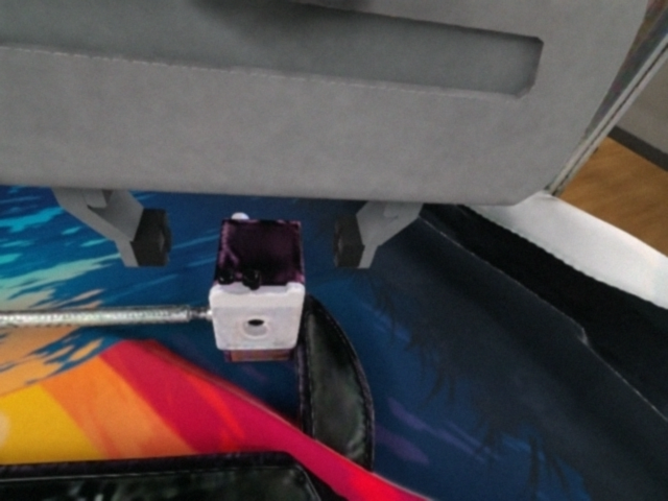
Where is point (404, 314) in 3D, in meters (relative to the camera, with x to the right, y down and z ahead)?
(0.054, 0.049, 0.284)

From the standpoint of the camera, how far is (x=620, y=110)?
30.0 cm

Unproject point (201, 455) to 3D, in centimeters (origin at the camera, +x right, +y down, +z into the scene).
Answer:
(-6.5, 10.2, 18.4)

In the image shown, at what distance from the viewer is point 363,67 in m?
0.091

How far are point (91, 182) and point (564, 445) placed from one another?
0.286 m

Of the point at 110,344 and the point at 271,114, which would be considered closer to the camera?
the point at 271,114

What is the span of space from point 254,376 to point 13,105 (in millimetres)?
187

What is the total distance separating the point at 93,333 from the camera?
22.9 cm

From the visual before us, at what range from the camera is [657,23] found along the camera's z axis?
0.253 metres

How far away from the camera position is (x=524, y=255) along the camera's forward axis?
0.349 meters

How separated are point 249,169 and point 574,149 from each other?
32.2cm

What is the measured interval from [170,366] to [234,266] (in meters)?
0.077

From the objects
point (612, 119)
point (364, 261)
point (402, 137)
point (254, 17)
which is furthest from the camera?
point (612, 119)

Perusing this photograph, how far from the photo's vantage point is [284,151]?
0.103 metres

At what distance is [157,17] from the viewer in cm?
7.8

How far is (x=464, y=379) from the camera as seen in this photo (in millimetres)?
254
